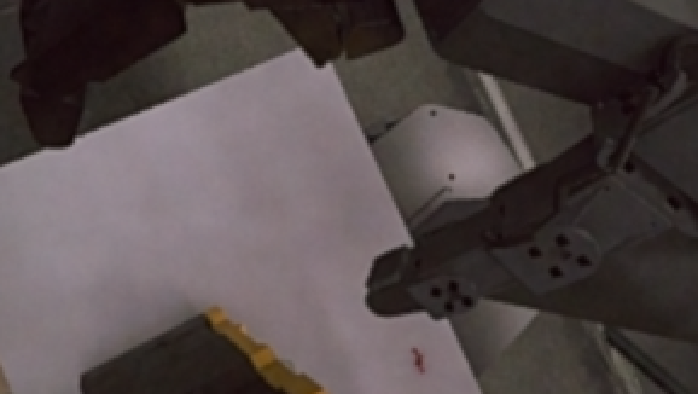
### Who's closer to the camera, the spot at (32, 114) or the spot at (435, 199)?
The spot at (32, 114).

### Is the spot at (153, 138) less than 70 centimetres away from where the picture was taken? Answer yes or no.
Yes.

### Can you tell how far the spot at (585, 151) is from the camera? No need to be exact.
17 centimetres.

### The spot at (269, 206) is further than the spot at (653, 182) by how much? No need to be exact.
45 centimetres.

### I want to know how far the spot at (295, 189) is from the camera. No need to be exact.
63 centimetres.

